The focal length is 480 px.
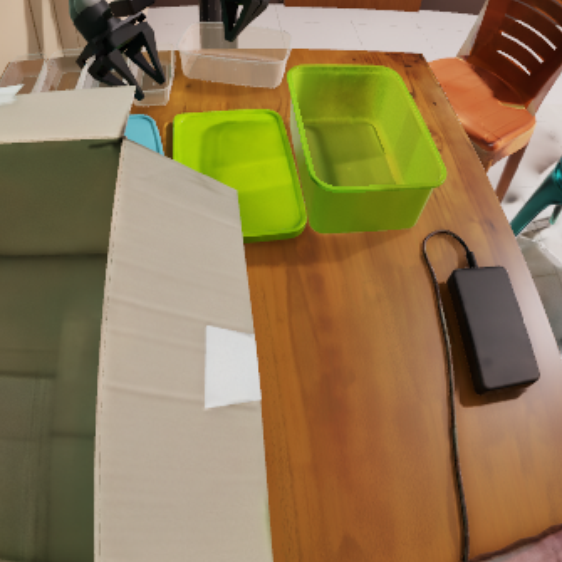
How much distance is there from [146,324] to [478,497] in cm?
36.1

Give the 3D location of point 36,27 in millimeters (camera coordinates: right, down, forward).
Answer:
(-530, -527, 830)

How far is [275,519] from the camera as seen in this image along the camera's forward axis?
0.409 m

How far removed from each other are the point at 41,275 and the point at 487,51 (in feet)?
4.746

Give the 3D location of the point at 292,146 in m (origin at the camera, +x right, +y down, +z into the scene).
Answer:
(0.017, -0.188, 0.655)

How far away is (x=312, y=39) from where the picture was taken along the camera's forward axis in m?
2.158

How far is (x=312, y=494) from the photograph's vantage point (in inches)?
16.68

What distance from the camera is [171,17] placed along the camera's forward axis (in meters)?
2.203

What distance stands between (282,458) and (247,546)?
151 millimetres

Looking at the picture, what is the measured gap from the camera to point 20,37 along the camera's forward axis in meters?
0.765

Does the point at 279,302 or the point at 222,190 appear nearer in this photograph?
the point at 222,190

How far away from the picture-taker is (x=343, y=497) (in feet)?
1.390

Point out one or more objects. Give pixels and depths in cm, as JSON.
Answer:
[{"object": "green plastic container", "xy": [356, 116], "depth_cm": 68.8}, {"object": "open cardboard box", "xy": [37, 302], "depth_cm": 49.2}, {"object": "clear plastic container", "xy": [272, 47], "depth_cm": 74.9}, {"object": "orange chair", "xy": [472, 83], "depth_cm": 132.8}]

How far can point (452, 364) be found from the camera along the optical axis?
0.495 metres

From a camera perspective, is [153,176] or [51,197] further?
[51,197]

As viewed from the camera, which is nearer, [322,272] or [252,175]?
[322,272]

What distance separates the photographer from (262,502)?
31.4cm
